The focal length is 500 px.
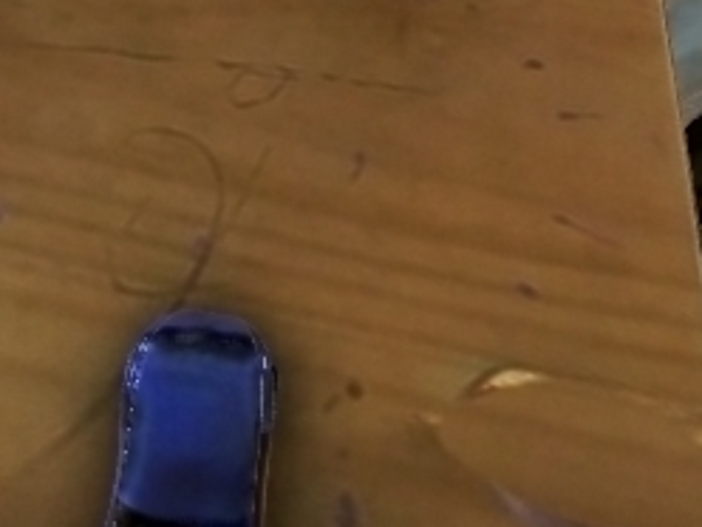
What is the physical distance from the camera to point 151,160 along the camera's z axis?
0.132m

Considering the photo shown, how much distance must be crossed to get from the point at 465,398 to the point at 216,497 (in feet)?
0.219

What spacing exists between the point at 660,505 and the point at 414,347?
0.062 m

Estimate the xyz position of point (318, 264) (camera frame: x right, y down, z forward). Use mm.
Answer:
(-11, -1, 137)

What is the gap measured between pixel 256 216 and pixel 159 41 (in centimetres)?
6.6

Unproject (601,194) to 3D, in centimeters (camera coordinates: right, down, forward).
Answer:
(6.6, -2.2, 16.3)

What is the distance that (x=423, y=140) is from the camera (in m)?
0.154

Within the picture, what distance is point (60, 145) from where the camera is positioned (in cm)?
12.6

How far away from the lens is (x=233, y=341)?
0.349 feet

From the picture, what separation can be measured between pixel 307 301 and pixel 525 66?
10.4 cm

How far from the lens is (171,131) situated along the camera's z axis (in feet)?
0.443

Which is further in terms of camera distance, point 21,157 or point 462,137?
point 462,137

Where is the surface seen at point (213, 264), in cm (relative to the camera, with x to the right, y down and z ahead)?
(-3.8, 0.0, 13.0)

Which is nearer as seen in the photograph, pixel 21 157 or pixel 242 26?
pixel 21 157

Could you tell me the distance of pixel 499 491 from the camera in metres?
0.136

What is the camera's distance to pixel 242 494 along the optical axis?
9.9 cm

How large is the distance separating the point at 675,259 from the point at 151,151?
0.146 metres

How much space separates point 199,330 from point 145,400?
1.8 cm

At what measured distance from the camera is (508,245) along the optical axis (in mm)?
152

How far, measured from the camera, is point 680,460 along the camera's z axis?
0.488 feet
